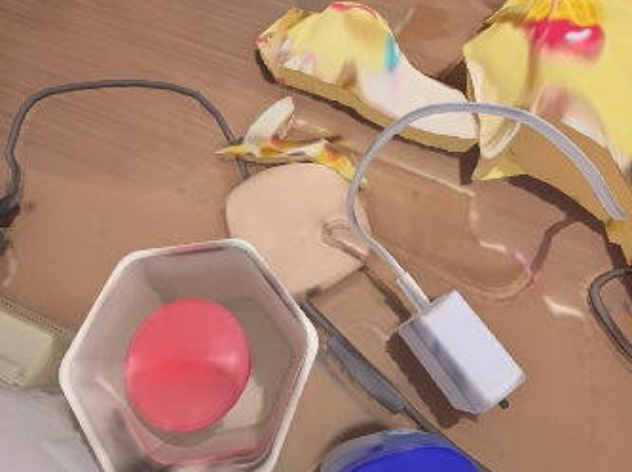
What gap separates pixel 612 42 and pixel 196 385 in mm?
255

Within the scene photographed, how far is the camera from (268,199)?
0.251 meters

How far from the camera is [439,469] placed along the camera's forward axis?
163 mm

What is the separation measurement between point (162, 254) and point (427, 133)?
0.580 ft

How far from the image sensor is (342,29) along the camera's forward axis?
0.260 metres

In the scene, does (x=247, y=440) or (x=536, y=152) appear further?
(x=536, y=152)

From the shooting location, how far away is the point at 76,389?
14.4 cm

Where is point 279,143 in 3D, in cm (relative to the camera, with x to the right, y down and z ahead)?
(-2.5, -6.0, 26.6)

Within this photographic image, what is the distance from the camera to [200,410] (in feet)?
0.534

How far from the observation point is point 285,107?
275 millimetres

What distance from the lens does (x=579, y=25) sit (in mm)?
222

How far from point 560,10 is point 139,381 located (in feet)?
0.885

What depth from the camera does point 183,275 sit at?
7.21 inches

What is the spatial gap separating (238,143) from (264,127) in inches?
0.79

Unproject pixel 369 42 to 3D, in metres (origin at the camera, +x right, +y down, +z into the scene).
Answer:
(0.030, -0.120, 0.259)

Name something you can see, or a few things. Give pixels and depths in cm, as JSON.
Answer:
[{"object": "blue lidded jar", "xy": [403, 436], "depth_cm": 18.6}, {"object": "yellow fabric scrap", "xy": [386, 90], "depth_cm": 26.2}]
